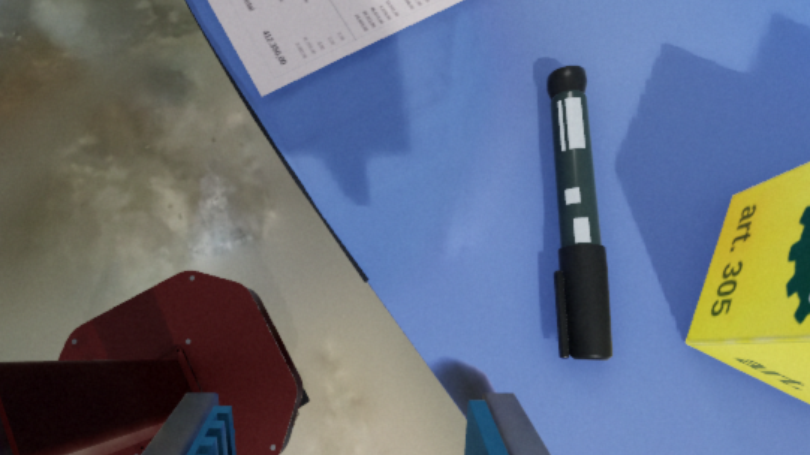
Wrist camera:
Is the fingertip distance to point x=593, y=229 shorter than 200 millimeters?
yes
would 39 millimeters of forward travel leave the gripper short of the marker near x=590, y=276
yes
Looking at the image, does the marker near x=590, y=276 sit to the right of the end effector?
yes
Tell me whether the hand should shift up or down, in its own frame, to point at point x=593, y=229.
up
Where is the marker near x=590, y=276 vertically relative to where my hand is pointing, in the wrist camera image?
2 millimeters up
